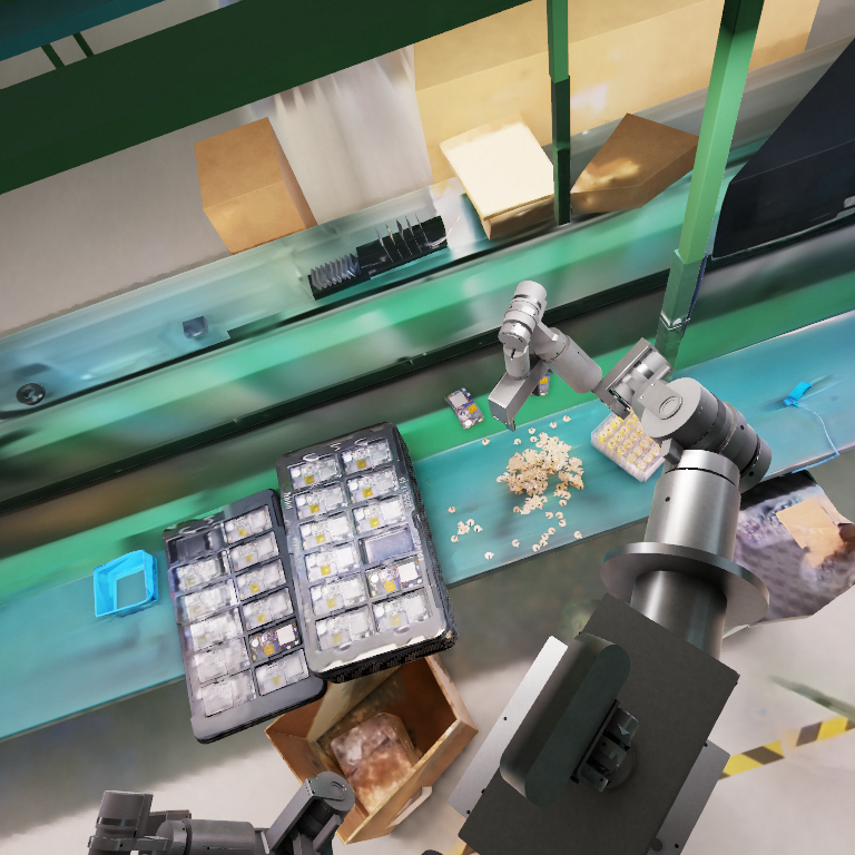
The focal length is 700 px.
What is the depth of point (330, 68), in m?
0.67
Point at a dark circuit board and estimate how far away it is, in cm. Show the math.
Position in the image: (392, 578)
Edges: (369, 586), (420, 569)
Span in pixels = sqrt((420 - 369)^2 + (586 - 569)^2) = 54 px
True span: about 13.0 cm
Distance = focal length * true span / span in pixels = 700 * 13.0 / 54 = 168.5 cm
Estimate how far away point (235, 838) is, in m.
1.09
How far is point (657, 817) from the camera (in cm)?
73.6
